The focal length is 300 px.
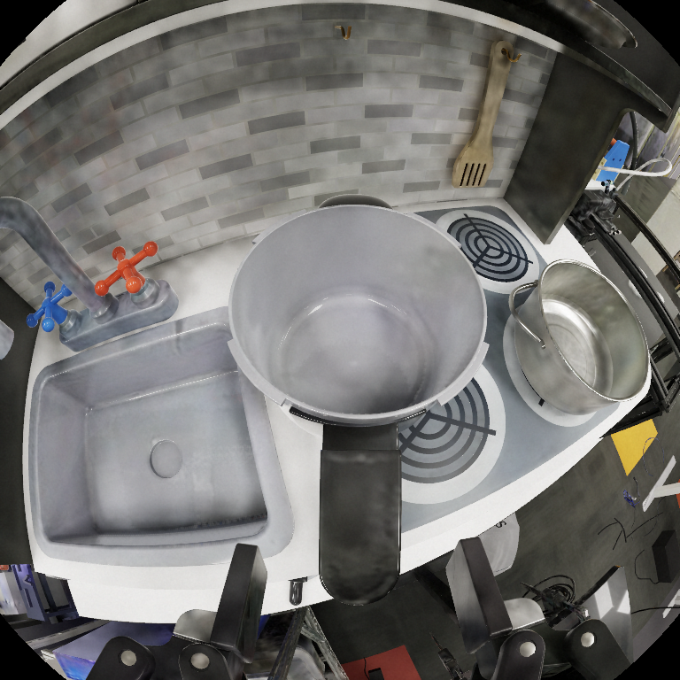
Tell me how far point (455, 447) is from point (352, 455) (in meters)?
0.107

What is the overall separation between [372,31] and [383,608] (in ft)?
6.074

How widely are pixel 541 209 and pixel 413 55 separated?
0.210 m

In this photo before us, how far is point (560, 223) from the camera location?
0.797ft

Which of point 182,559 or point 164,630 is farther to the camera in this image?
point 164,630

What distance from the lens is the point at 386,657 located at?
92.5 cm

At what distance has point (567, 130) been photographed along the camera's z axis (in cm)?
17.9

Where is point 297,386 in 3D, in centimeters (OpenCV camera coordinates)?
(-2.9, 3.1, 19.8)

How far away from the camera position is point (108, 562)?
5.09 inches

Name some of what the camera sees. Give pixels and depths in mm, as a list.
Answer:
- silver pot [576,316]: 223 mm
- grey pot [351,369]: 204 mm
- wooden spatula [481,163]: 242 mm

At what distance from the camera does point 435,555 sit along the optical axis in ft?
1.789

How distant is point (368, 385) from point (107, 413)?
0.940ft

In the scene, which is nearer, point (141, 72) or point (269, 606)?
point (141, 72)

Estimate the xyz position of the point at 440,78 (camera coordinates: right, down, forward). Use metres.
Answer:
(0.081, -0.211, 0.168)

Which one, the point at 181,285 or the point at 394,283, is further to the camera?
the point at 181,285

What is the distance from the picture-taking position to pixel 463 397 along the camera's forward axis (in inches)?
7.68

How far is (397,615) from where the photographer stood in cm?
105.8

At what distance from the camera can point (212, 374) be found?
0.278 metres
